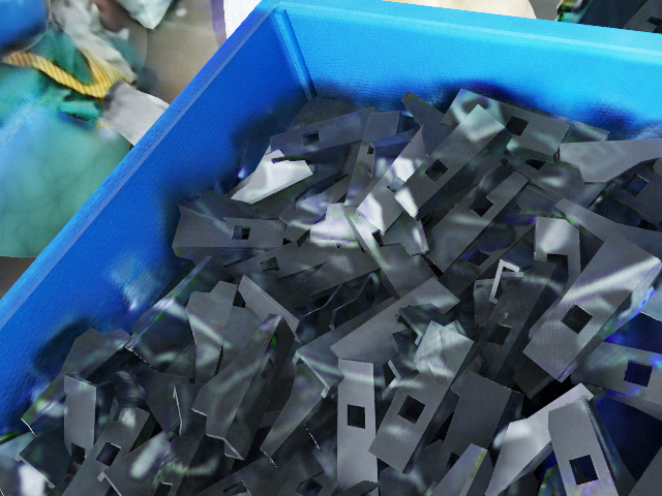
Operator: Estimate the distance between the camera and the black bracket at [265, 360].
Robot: approx. 25.2 cm
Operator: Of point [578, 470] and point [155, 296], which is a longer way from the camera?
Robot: point [155, 296]
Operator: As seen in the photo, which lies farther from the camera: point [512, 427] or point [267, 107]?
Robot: point [267, 107]
